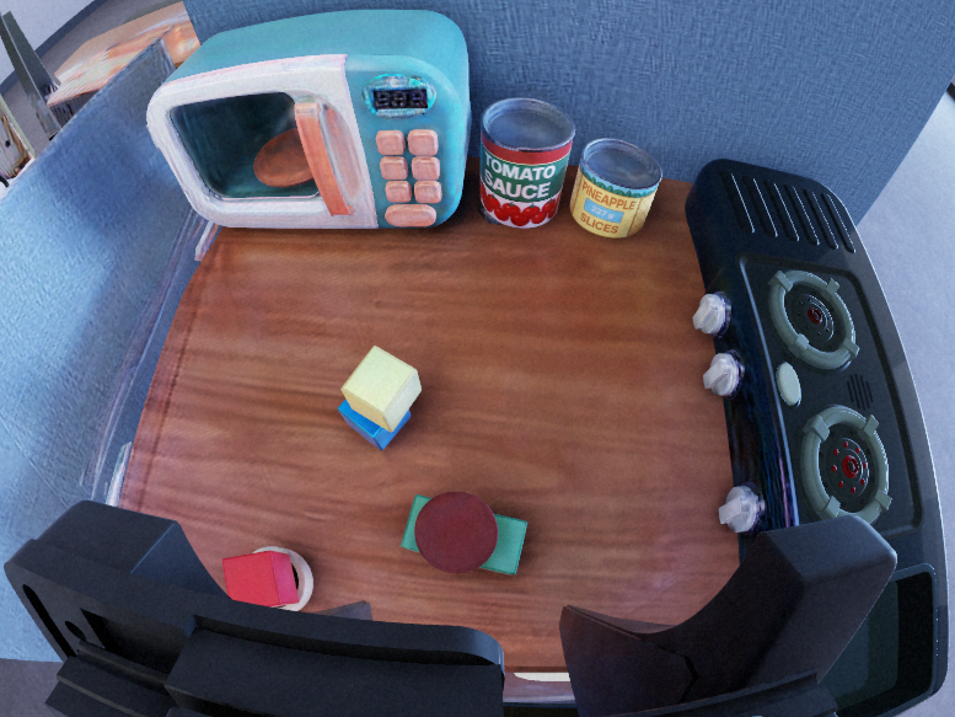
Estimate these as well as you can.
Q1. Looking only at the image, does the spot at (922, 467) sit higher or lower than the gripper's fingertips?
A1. In the image, the spot at (922, 467) appears higher than the gripper's fingertips.

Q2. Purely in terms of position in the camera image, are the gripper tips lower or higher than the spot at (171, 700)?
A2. In the camera image, the gripper tips appear higher than the spot at (171, 700).

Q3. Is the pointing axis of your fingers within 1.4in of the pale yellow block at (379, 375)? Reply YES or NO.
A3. NO

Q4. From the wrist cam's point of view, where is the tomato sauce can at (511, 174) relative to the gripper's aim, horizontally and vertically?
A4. Roughly 1.2in right and 5.8in up.

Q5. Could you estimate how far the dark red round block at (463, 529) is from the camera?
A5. Approximately 8.7in.

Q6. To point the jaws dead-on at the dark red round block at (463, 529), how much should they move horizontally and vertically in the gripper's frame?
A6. It's 0.1in left and 0.9in down.

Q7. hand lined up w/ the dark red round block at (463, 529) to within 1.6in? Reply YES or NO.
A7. YES

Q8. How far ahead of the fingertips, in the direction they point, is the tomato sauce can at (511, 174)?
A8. About 9.3in along the axis.

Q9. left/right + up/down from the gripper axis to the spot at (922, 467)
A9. It's 13.1in right and 1.1in down.

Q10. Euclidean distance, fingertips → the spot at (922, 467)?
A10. My estimate: 13.5in.

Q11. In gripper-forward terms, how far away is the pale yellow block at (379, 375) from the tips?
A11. About 4.7in, forward only.

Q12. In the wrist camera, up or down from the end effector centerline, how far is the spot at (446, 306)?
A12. Just 2.1in up.

